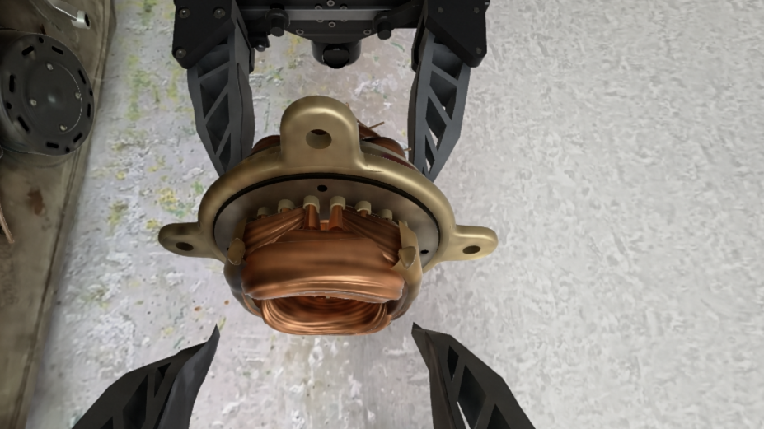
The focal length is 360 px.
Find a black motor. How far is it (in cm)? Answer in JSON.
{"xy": [11, 101], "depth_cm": 24.9}
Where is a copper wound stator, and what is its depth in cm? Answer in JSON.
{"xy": [350, 201], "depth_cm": 12.0}
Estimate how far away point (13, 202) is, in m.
0.28
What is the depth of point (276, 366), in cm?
32.9
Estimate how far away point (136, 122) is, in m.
0.39
